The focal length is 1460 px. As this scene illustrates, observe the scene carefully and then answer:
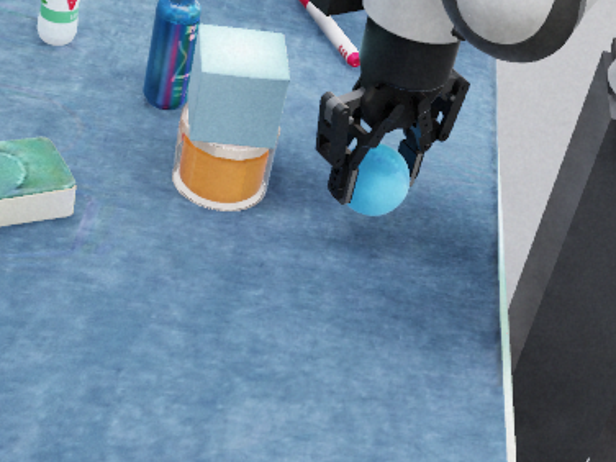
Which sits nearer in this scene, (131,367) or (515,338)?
(131,367)

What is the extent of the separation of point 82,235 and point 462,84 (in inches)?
13.06

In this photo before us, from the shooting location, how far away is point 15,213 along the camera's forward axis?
1173mm

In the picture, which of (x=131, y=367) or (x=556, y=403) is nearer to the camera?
(x=131, y=367)

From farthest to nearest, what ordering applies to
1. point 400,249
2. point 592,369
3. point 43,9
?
point 592,369, point 43,9, point 400,249

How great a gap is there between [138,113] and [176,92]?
3.9 cm

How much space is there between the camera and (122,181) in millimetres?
1254

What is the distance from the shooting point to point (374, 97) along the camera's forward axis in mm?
1141

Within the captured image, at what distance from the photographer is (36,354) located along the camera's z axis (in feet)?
3.513

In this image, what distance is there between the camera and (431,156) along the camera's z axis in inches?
54.16

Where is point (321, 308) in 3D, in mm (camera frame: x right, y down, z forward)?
(11, 62, 1172)

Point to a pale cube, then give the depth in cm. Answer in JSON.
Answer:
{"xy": [226, 71], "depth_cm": 116.8}

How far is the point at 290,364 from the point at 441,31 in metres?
0.275

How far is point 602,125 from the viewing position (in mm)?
1534

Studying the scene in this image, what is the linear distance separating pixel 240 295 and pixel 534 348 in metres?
0.623

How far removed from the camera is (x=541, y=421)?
1763 mm

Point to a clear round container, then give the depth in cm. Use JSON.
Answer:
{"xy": [249, 187], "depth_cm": 124.0}

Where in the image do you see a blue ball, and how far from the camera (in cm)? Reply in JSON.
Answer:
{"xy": [392, 179], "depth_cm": 119.7}

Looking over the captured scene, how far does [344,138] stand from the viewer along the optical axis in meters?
1.149

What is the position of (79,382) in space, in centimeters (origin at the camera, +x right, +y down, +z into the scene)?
(-16.4, 10.9, 105.7)
